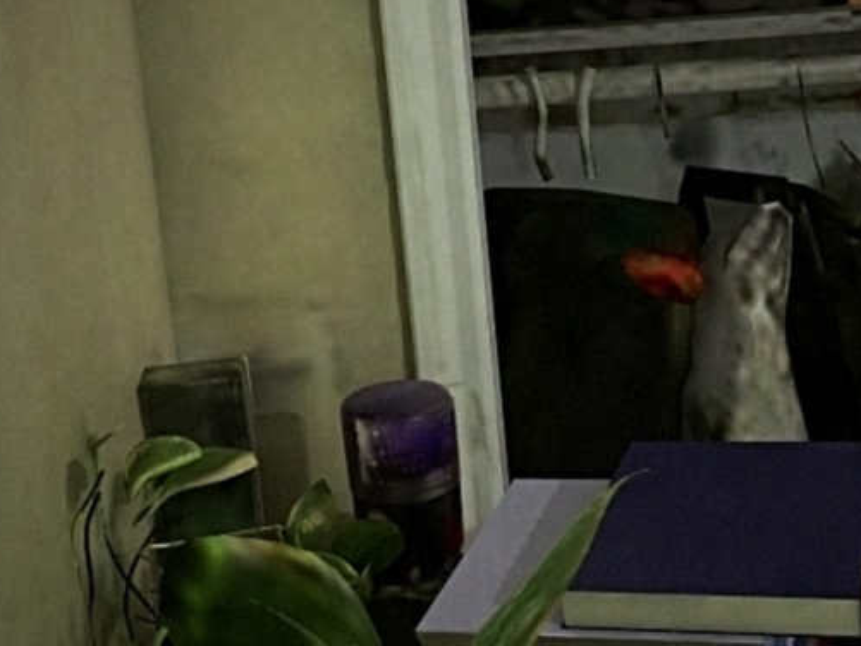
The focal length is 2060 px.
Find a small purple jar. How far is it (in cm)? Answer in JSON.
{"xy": [389, 466], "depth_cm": 149.9}
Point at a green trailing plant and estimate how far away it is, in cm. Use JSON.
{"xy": [274, 585], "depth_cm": 67.7}
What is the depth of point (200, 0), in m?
1.64
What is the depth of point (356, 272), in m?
1.70
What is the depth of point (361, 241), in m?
1.70
